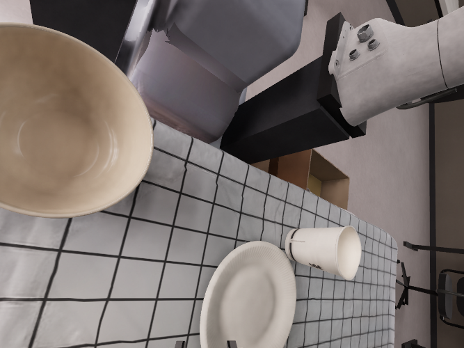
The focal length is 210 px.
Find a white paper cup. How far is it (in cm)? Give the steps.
Pixel: (307, 249)
Edge pixels: (316, 268), (331, 227)
Span in pixels = sqrt((331 - 316)^2 + (268 - 227)^2) = 44 px
Actual span ≈ 6.2 cm
Distance = focal length * actual span / span in pixels = 210 * 6.2 / 44 = 29.6 cm
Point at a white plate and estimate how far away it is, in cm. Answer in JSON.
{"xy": [244, 289], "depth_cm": 27.9}
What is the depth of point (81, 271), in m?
0.180
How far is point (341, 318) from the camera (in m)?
0.434
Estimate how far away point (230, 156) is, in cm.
28.1
